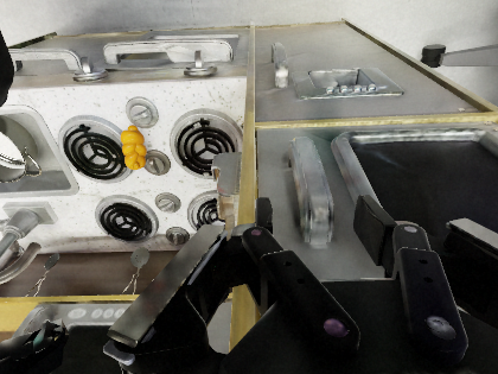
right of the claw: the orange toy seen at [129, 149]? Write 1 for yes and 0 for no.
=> 0
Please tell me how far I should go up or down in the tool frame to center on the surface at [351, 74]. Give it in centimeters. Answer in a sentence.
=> The up/down move of the end effector in its own frame that lines it up with the surface at [351, 74] is 6.0 centimeters up.
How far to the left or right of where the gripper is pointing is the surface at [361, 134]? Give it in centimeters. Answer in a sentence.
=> The lateral shift required before the jaws line up with the surface at [361, 134] is 6.6 centimeters right.
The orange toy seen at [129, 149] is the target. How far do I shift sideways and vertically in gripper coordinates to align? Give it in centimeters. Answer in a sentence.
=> The sideways and vertical offset from the gripper's axis to the orange toy seen at [129, 149] is 24.6 centimeters left and 5.5 centimeters down.
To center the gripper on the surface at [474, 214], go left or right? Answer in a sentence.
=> The lateral correction needed for the surface at [474, 214] is to the right.
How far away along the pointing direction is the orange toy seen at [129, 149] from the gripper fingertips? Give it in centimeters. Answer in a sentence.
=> Ignoring sideways offset, the orange toy seen at [129, 149] is ahead of the fingertips along the tool axis by 34.5 centimeters.
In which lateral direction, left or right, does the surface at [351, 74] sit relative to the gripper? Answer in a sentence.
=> To bring the tool in line with the surface at [351, 74], nudge it right.
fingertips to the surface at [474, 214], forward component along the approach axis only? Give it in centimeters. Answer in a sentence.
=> Measured along the approach axis, the fingertips are short of the surface at [474, 214] by 2.4 centimeters.
